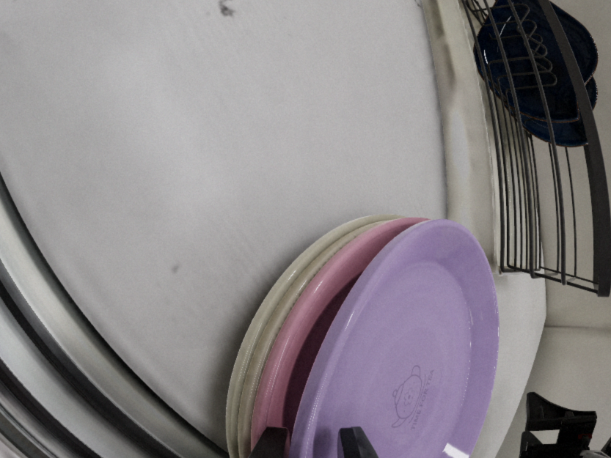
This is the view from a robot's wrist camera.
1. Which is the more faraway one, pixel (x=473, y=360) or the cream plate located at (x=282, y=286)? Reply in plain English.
Of the pair pixel (x=473, y=360) and the cream plate located at (x=282, y=286), the one farther out is pixel (x=473, y=360).
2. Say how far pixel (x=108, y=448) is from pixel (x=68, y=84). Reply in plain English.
The distance of pixel (x=108, y=448) from pixel (x=68, y=84) is about 0.170 meters.
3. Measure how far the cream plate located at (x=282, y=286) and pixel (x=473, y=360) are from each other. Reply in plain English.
Measured in 3D, the distance from the cream plate located at (x=282, y=286) to pixel (x=473, y=360) is 0.177 meters.
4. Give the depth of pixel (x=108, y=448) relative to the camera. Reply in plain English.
The range from the camera to pixel (x=108, y=448) is 0.098 meters.
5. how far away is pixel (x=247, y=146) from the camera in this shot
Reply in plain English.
The estimated depth of pixel (x=247, y=146) from the camera is 0.145 meters.
